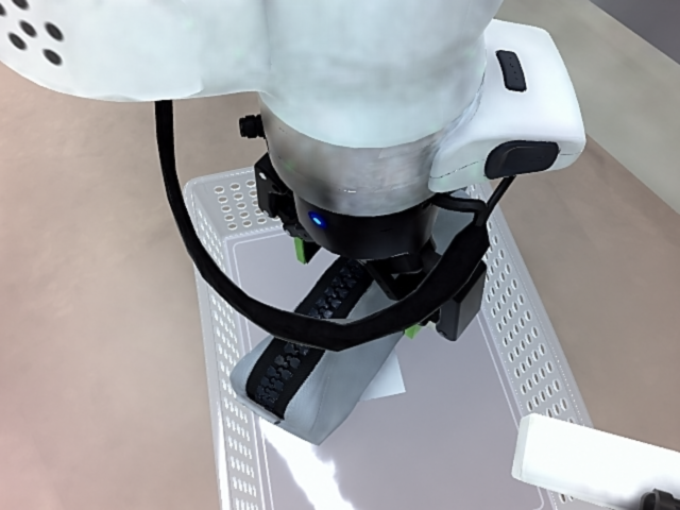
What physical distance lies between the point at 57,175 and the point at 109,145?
0.052 meters

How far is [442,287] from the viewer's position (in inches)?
11.13

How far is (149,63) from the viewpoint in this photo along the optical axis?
0.578 ft

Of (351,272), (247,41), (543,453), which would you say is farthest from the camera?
(351,272)

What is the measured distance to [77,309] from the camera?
0.489 meters

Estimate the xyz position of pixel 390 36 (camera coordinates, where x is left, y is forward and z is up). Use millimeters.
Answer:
(-14, 168, 59)

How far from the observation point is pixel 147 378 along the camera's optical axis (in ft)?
1.513

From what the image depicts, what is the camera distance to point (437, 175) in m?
0.239

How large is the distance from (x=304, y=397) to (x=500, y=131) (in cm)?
20.8

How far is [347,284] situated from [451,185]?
14.7cm

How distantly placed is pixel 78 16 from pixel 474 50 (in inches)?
4.74

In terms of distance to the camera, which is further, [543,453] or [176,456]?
[176,456]

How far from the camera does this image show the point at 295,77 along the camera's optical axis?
0.191 metres

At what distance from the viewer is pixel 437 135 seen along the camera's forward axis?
219mm

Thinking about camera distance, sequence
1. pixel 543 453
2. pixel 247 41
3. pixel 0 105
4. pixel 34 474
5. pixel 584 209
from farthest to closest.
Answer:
1. pixel 0 105
2. pixel 584 209
3. pixel 34 474
4. pixel 247 41
5. pixel 543 453

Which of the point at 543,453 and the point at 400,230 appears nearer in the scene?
the point at 543,453

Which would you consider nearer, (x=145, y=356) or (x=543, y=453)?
(x=543, y=453)

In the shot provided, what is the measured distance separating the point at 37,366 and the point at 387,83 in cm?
39.5

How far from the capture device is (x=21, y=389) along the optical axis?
0.461 meters

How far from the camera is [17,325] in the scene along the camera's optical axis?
0.484 metres

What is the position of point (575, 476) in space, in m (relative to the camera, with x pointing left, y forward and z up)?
(-0.054, 0.143, -0.051)

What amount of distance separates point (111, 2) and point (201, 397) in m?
0.342

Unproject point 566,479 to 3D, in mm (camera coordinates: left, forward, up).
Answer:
(-52, 143, -52)
